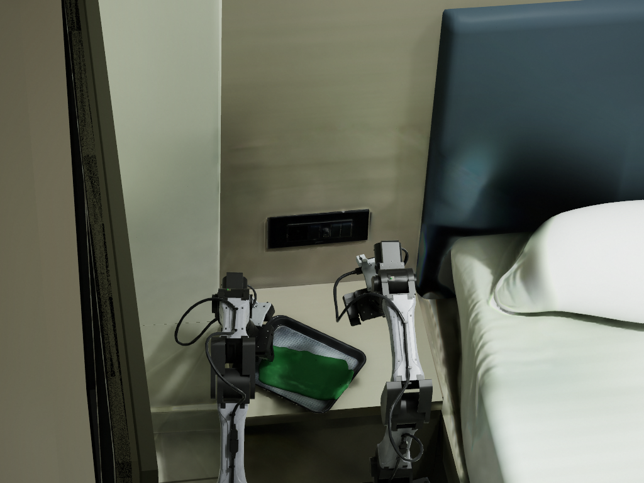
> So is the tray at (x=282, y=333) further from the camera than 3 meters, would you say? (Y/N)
Y
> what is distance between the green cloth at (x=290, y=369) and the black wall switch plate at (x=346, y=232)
around 0.3 meters
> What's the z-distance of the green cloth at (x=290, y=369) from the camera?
around 4.4 meters
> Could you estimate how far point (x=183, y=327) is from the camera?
around 4.5 meters
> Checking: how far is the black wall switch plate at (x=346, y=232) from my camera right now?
around 4.5 meters
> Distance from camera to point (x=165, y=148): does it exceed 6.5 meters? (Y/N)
N
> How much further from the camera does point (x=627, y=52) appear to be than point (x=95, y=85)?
around 1.4 meters
